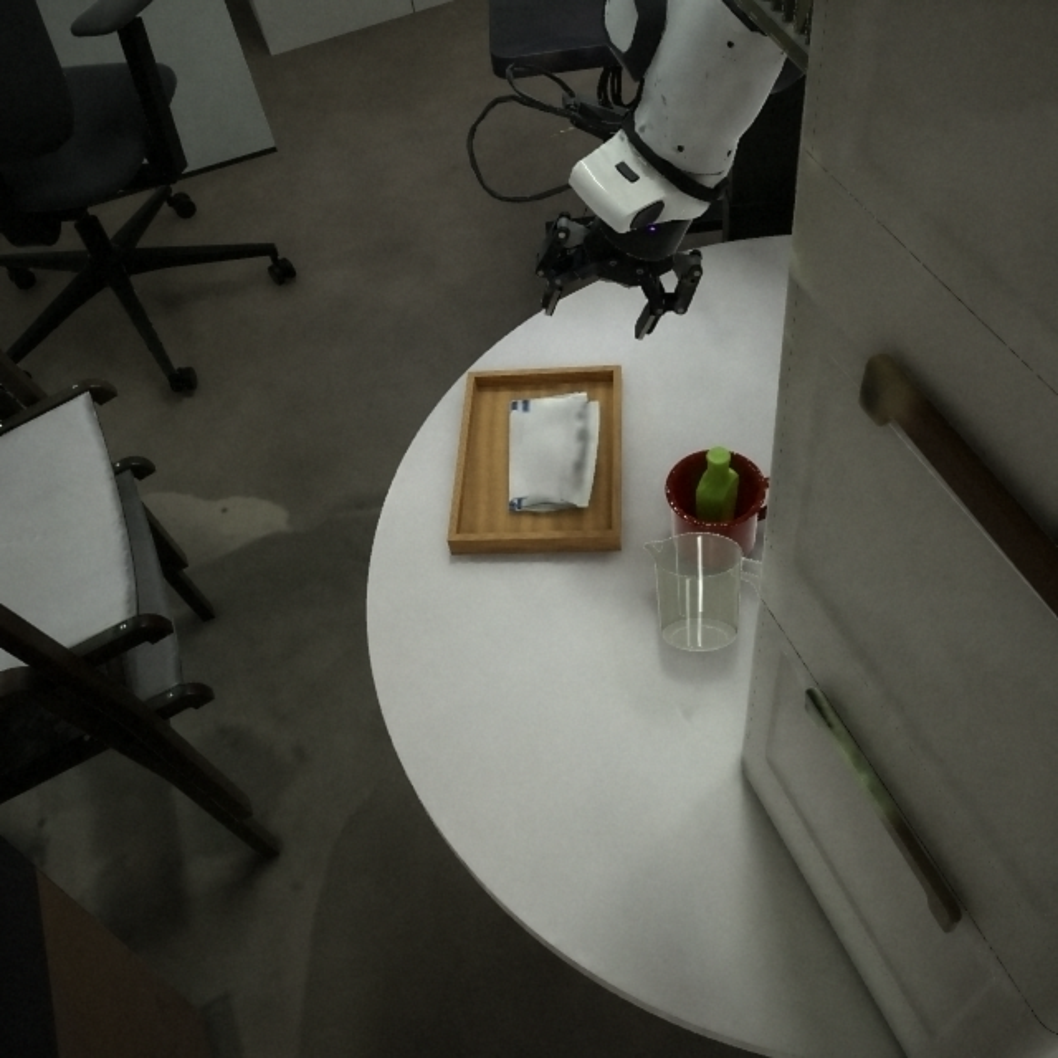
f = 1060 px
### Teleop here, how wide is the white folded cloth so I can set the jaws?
9.3 cm.

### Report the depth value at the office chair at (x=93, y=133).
205.0 cm.

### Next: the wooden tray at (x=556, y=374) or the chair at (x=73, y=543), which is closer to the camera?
The wooden tray.

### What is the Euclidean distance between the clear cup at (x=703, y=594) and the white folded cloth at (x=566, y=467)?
23.4 cm.

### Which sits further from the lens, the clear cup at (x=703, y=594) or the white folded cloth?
The white folded cloth.

